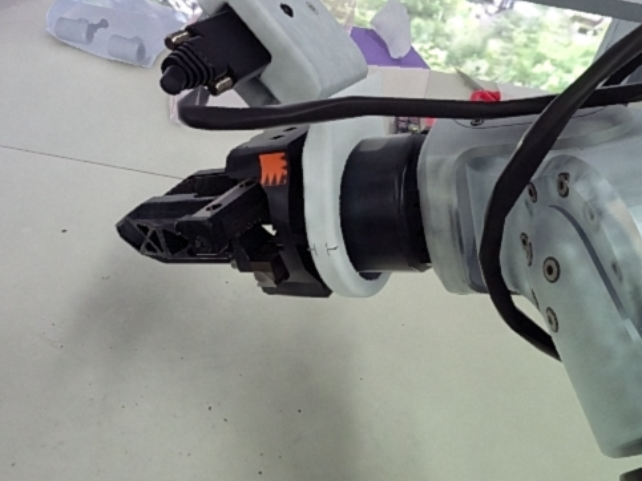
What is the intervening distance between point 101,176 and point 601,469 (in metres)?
0.43

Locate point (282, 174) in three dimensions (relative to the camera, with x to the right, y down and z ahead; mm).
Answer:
(-13, -23, 194)

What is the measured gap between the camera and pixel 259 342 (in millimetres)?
366

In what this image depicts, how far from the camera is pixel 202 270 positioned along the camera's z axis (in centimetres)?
41.0

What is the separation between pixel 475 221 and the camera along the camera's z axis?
0.18m

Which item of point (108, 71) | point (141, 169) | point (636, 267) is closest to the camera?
point (636, 267)

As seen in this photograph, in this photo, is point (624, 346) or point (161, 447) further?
point (161, 447)

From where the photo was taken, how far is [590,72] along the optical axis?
12.0 centimetres

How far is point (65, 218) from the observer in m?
0.43

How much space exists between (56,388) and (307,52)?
0.809 feet

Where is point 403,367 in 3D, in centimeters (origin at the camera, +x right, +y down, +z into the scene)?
(5.4, 8.3, 37.1)

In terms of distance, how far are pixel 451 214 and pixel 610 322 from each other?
6.5 centimetres

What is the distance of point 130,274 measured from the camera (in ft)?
1.29

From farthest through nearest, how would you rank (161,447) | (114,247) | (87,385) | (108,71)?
(108,71)
(114,247)
(87,385)
(161,447)

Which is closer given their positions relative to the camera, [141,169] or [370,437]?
[370,437]

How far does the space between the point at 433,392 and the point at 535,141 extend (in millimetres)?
265

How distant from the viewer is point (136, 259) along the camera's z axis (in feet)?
1.33

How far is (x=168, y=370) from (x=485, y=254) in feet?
0.81

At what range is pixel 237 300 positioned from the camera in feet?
1.28

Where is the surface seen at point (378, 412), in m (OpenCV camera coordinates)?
(0.034, 0.103, 0.340)

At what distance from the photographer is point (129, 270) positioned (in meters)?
0.40

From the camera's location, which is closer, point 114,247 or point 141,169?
point 114,247

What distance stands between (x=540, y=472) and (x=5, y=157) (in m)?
0.47
